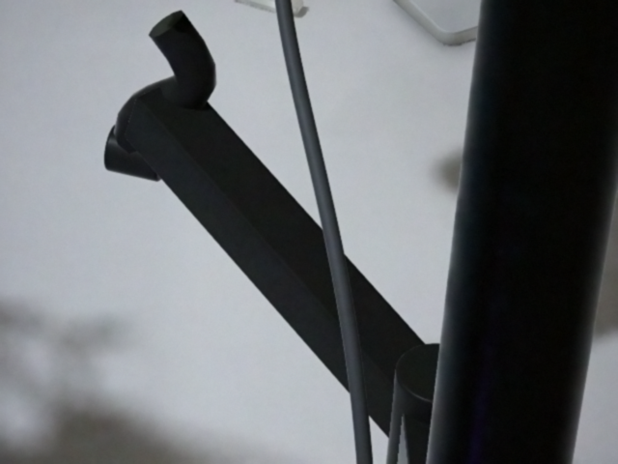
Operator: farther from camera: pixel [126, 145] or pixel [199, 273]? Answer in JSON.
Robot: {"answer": "pixel [199, 273]"}
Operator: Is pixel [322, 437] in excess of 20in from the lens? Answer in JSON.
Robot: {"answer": true}
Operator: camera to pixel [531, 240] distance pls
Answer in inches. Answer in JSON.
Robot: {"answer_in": 19.7}
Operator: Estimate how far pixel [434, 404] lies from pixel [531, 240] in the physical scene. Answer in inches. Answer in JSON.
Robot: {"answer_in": 2.4}
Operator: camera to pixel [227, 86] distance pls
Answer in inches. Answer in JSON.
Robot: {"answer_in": 38.4}
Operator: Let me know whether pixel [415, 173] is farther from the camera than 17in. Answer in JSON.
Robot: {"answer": true}
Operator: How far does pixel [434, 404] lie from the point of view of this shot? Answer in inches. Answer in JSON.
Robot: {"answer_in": 21.6}
